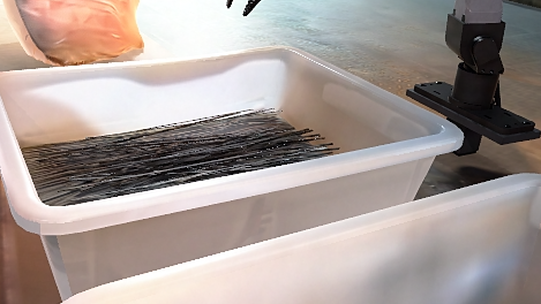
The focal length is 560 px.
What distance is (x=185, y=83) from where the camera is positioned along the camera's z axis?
687 mm

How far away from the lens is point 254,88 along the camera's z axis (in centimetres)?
74.5

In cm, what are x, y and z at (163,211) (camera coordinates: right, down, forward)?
(-7.5, 4.1, 38.4)

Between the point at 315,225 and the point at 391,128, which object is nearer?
the point at 315,225

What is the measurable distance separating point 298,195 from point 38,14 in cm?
70.8

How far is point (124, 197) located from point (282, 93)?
415mm

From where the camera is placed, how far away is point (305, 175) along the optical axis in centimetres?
44.3

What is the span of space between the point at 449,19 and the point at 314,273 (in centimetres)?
66.5

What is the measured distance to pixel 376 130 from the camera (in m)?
0.622

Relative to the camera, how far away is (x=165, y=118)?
686 millimetres

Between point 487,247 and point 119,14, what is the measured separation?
0.830 m

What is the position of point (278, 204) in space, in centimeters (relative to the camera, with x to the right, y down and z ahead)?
(0.6, 4.4, 47.0)

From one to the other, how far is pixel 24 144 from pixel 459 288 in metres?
0.461

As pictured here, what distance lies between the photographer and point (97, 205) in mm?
365

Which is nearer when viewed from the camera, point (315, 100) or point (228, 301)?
point (228, 301)

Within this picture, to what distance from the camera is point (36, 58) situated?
1004 millimetres

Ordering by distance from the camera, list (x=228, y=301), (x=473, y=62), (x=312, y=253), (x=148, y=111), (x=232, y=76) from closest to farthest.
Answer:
1. (x=228, y=301)
2. (x=312, y=253)
3. (x=148, y=111)
4. (x=232, y=76)
5. (x=473, y=62)

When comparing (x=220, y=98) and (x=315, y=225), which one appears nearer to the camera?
(x=315, y=225)

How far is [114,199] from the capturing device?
374mm

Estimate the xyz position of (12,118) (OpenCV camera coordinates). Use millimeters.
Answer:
(-283, -37, 584)

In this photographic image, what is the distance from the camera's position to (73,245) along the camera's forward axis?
1.249ft

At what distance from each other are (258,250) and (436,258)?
0.506ft

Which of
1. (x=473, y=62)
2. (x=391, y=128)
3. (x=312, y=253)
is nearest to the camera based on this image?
(x=312, y=253)
